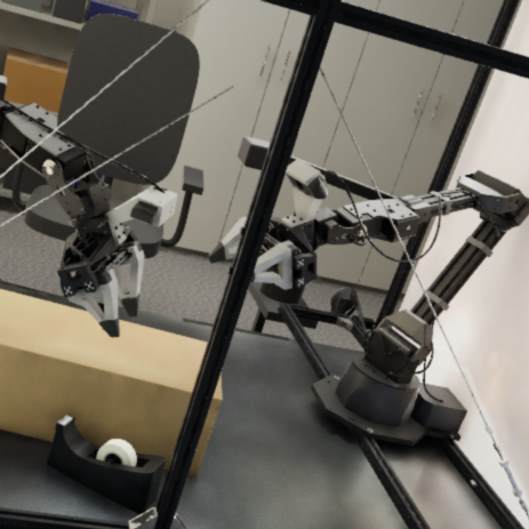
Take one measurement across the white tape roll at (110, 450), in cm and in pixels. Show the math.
True size ≈ 4.8 cm
Opposite edges: (99, 449), (135, 453)
Size in pixels = √((135 − 99)² + (453 − 449)²) = 36 px
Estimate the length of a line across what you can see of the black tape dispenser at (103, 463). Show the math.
True size ≈ 15.3 cm
Opposite edges: (52, 441), (158, 488)
Size in pixels = √((158 − 52)² + (488 − 441)²) = 116 px
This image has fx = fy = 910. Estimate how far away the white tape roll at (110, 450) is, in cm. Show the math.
Depth = focal length × true size / size in pixels = 910 × 4.8 / 36 = 121.3 cm
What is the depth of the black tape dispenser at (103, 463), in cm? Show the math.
Depth = focal length × true size / size in pixels = 910 × 15.3 / 116 = 120.0 cm
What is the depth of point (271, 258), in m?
1.243
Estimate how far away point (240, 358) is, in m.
1.710
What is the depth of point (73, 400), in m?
1.237
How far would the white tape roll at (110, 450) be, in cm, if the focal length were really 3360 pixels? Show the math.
Depth = focal length × true size / size in pixels = 3360 × 4.8 / 36 = 448.0 cm
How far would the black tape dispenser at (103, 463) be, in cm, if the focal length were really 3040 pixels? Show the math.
Depth = focal length × true size / size in pixels = 3040 × 15.3 / 116 = 401.0 cm
